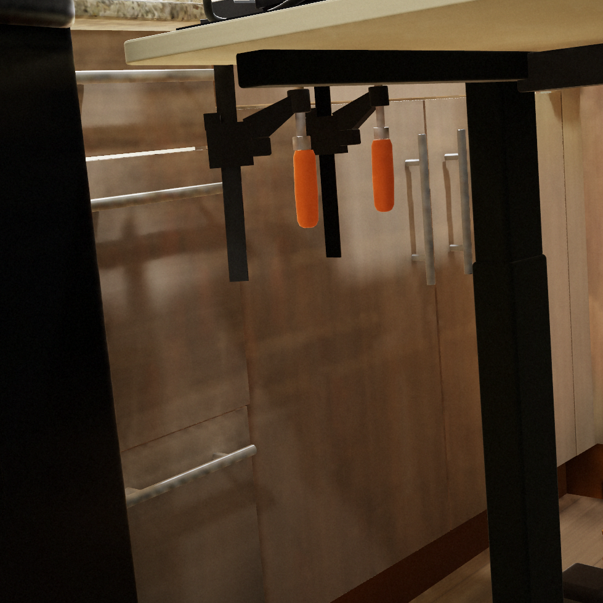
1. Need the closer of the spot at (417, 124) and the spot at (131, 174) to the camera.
The spot at (131, 174).
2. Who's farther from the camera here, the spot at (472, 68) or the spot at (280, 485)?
The spot at (280, 485).
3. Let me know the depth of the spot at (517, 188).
About 48.1 inches.
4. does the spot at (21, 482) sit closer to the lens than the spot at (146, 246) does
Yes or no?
Yes.
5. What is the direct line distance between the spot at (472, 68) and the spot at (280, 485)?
About 21.0 inches.
